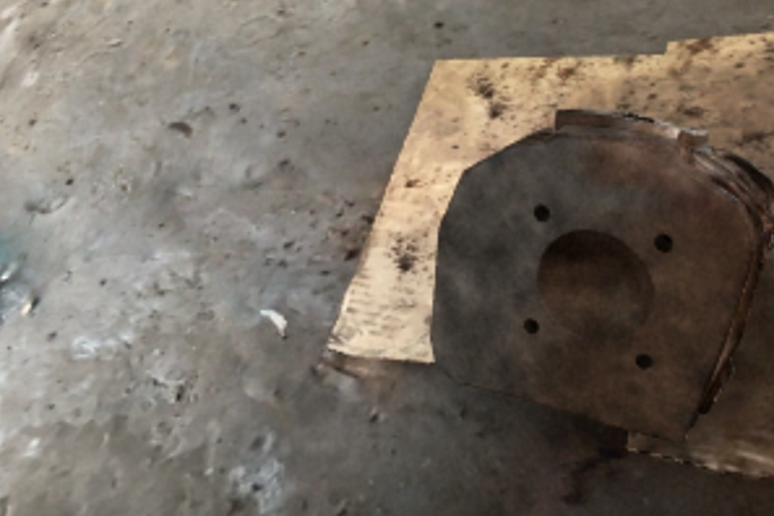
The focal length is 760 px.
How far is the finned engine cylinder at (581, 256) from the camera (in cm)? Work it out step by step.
Real size ≈ 17.3 cm
Edges: (441, 218), (752, 304)
Size in the image = √((752 - 441)² + (304 - 218)²) = 323 px
Depth = focal length · real size / size in the image = 760 · 17.3 / 323 = 40.7 cm
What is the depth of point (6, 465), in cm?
61.6
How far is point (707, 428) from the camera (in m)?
0.476
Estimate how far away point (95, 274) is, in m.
0.702
